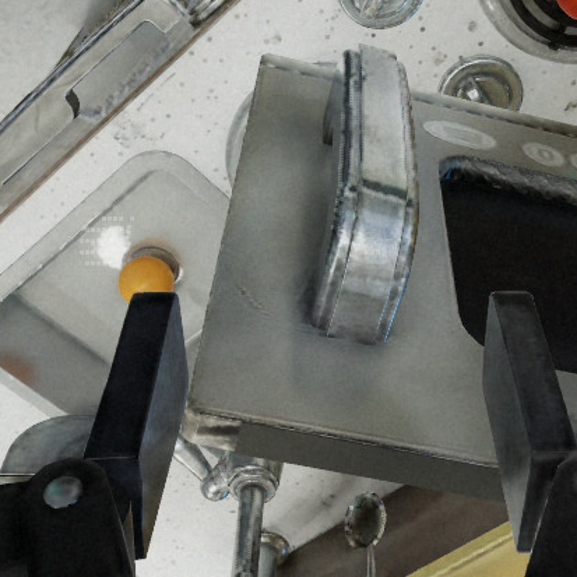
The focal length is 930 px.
Along the line the hand is pointing, how far ahead of the fingertips does the point at <537, 119> lie?
About 169 mm.
How much do the fingers need to go left or right to get in line with the point at <537, 119>?
Right 69 mm.
